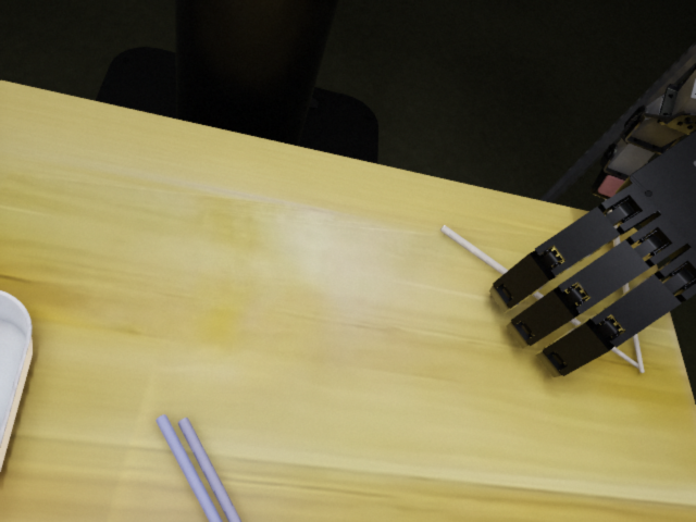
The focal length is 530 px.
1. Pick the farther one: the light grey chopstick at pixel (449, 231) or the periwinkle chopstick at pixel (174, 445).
the light grey chopstick
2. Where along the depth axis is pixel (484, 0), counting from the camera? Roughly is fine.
about 86 inches
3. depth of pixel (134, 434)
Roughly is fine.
about 15 inches
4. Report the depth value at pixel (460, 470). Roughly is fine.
about 17 inches
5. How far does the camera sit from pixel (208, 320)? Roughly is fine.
about 18 inches
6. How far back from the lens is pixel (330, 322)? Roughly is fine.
about 19 inches
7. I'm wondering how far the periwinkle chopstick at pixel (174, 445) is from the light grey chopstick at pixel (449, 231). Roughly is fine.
about 13 inches
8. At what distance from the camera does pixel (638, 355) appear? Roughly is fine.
about 21 inches
